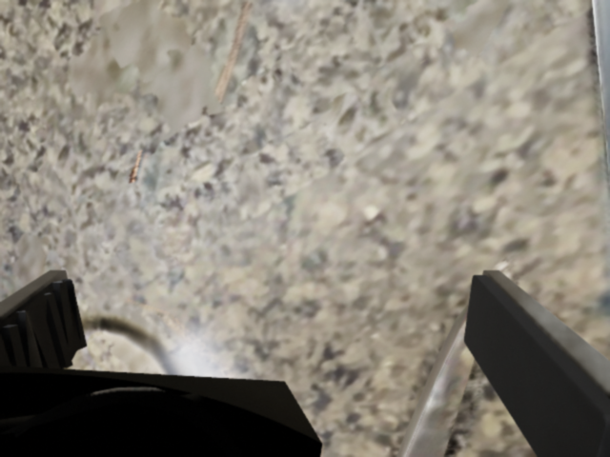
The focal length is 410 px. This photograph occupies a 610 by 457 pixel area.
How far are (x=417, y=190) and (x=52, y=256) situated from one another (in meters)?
0.185

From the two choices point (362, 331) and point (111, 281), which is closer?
point (362, 331)

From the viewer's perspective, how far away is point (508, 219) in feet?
0.525

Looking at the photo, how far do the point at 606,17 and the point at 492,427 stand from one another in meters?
0.160

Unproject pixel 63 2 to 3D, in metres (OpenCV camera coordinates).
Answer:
(-0.113, -0.106, 0.194)

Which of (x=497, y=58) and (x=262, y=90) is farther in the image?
(x=262, y=90)

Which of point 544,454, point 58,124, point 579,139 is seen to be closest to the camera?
point 544,454

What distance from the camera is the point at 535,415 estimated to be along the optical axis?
7.3 centimetres

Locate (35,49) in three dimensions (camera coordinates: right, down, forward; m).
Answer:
(-0.131, -0.087, 0.201)

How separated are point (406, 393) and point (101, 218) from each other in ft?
0.542

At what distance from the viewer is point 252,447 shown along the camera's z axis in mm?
17

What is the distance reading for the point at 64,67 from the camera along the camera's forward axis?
199 mm

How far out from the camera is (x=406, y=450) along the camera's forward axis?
0.165 m

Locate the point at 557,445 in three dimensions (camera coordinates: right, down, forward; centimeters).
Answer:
(4.1, 3.5, 6.7)

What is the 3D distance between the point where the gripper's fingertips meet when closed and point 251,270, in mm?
87

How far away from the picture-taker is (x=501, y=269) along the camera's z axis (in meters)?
0.163

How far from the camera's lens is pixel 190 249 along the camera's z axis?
0.195m

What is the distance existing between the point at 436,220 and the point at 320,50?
8.3cm

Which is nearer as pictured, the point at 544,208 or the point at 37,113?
the point at 544,208

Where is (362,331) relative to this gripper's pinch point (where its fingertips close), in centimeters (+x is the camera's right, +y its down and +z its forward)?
(3.2, 2.5, 7.7)

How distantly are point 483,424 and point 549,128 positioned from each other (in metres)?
0.121

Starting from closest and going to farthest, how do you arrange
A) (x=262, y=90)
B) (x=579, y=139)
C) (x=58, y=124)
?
(x=579, y=139), (x=262, y=90), (x=58, y=124)

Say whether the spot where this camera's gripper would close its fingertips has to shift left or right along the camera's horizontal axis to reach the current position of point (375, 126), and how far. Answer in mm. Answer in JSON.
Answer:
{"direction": "right", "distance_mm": 36}

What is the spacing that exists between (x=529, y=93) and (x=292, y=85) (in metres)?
0.091

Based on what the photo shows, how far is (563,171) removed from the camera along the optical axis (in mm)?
153

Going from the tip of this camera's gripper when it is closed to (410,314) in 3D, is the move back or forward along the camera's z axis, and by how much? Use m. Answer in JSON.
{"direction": "forward", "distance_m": 0.071}

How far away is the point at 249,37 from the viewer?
6.90 inches
